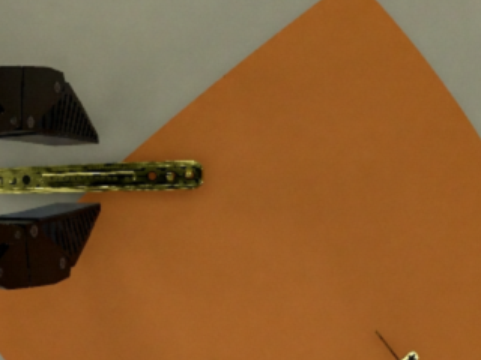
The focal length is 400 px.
Sideways adjustment for the gold metal bar at pixel (96,182)?
Answer:
Maybe 0.2 in right.
What's the offset between my fingertips and the spot at pixel (411,53), per axis of my own frame?
Answer:
Travel 7.6 in right, 2.9 in up and 1.1 in forward.
You're looking through the wrist camera. How would you move to aim straight at the spot at pixel (322,2)?
Answer:
That's 5.4 in right and 4.1 in up.
